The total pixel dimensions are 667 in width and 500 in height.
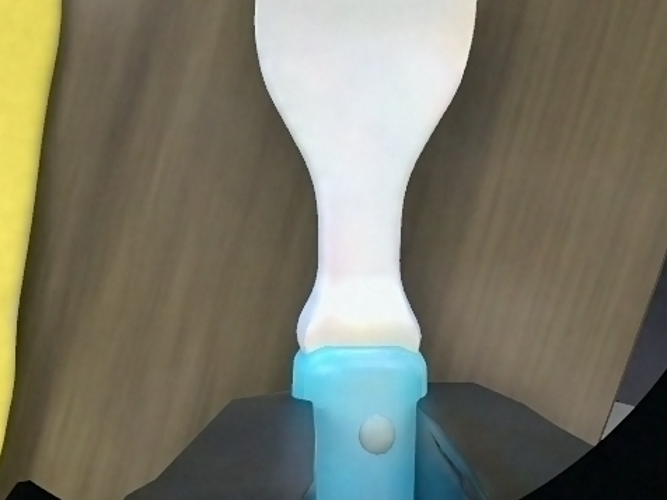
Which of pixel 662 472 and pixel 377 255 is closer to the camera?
pixel 662 472

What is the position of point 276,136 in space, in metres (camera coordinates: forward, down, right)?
(0.084, -0.014, -0.007)

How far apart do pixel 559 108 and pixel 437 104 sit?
0.02 m

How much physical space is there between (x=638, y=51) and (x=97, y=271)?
0.238 feet

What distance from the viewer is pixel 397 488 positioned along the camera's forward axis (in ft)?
0.24

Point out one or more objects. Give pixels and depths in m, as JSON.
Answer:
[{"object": "toy fork", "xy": [355, 83], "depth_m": 0.070}]

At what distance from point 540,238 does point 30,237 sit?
6.5 centimetres

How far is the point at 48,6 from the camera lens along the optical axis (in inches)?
3.04

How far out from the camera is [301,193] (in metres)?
0.09

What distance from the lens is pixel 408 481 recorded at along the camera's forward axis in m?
0.07

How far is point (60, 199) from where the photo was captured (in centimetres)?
8.3

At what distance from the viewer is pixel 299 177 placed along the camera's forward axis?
0.278 feet

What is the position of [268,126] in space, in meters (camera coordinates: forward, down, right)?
(0.083, -0.015, -0.008)

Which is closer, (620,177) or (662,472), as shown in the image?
(662,472)

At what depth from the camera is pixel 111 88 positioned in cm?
8.1

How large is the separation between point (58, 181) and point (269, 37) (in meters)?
0.04

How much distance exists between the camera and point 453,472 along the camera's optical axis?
0.187ft
